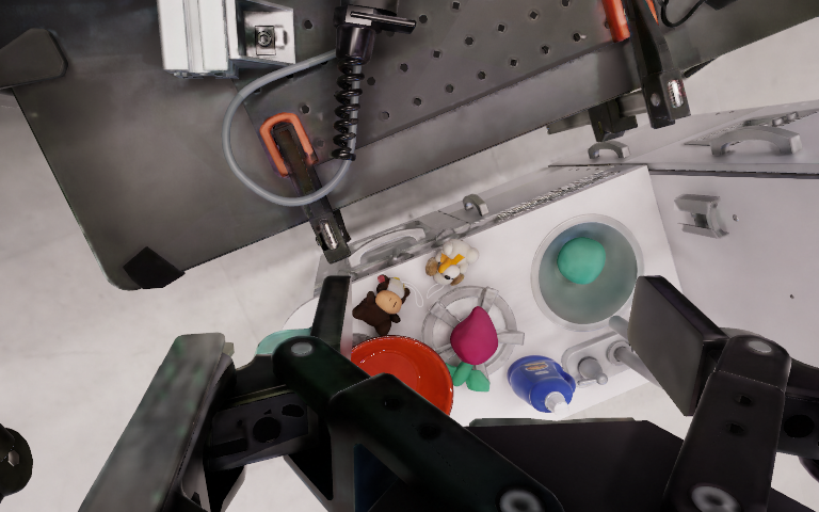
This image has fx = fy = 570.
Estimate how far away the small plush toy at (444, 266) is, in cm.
76.5
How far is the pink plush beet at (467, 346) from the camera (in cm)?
73.5
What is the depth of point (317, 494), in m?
0.112
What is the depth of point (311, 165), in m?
0.396
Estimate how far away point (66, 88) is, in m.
0.387
